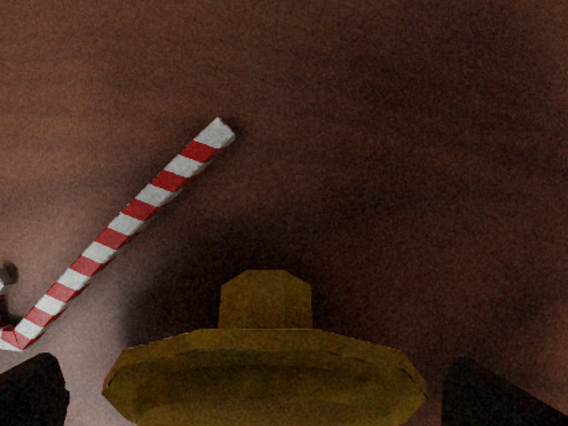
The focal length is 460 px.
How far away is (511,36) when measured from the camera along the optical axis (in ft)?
0.418

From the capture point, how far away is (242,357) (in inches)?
2.71

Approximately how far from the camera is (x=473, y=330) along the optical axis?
0.123 m

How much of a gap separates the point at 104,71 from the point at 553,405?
17.7 cm

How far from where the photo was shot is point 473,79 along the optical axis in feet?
0.415

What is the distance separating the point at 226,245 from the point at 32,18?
10.0 centimetres

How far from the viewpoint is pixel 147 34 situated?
12.6 cm

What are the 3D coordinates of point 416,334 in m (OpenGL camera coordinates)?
(0.038, -0.034, -0.123)

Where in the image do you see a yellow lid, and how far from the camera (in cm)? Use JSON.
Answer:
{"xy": [289, 406], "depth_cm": 7.3}

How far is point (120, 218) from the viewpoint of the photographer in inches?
4.57

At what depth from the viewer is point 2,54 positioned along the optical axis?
0.410 ft

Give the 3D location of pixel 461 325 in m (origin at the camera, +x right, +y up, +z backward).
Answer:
(0.052, -0.032, -0.123)

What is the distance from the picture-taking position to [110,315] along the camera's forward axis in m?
0.122

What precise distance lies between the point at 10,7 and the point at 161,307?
0.377ft

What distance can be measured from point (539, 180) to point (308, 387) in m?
0.100

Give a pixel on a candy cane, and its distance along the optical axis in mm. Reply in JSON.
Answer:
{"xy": [88, 259], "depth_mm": 116}
